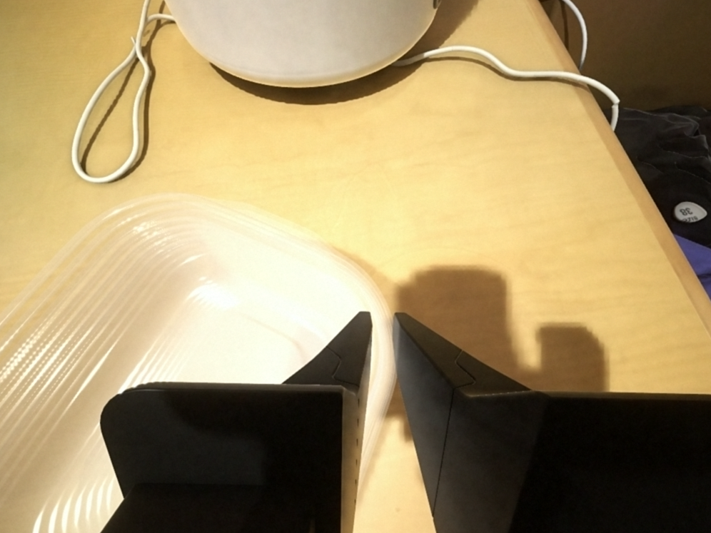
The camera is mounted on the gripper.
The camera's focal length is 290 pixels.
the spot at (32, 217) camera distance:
24 cm
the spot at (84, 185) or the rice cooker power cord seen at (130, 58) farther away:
the rice cooker power cord seen at (130, 58)
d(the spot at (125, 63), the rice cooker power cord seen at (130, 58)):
1 cm
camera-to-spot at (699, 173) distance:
47 cm
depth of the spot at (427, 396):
7 cm
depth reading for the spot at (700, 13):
46 cm
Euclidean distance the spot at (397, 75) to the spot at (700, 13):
57 cm
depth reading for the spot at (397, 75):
30 cm
